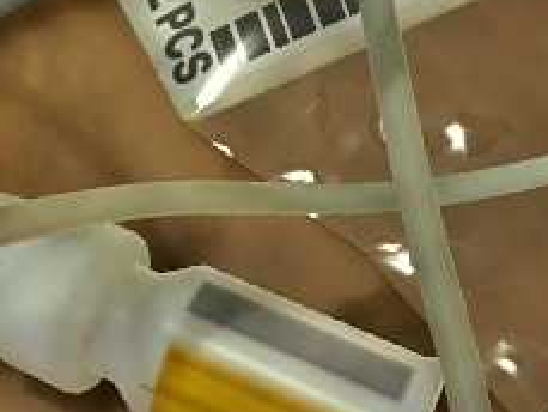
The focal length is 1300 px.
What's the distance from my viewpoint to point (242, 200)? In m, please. approx. 0.129 m
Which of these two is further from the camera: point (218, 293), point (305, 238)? point (305, 238)
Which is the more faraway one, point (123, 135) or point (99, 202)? point (123, 135)
